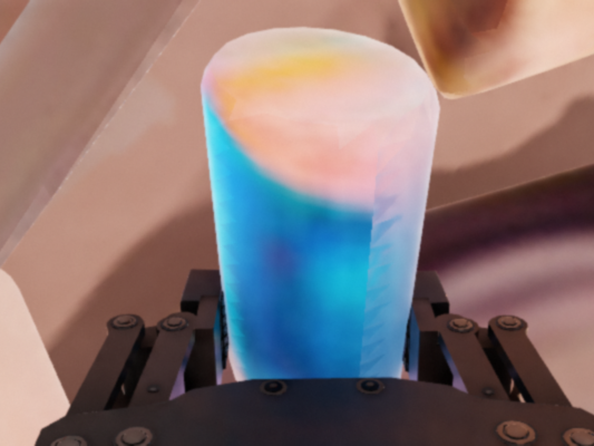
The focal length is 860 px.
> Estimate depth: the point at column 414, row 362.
around 180 mm
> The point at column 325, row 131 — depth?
around 133 mm
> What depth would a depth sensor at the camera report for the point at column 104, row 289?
around 238 mm
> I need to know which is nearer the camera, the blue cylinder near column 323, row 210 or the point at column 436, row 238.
the blue cylinder near column 323, row 210
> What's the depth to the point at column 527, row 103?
around 279 mm
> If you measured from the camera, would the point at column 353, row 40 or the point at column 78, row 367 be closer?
the point at column 353, row 40
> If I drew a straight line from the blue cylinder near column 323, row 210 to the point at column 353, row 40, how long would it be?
around 35 mm
